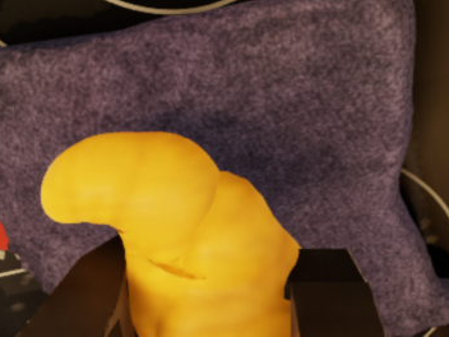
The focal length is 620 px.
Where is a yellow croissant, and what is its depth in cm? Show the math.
Location: (211, 259)
Endpoints: (127, 281), (252, 186)
Size in pixels = √((252 - 127)² + (281 - 186)²) = 157 px
Real size ≈ 2.7 cm
Distance = focal length × real size / size in pixels = 620 × 2.7 / 157 = 10.7 cm
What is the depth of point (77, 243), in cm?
14.2
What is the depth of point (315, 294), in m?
0.100
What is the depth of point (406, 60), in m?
0.118
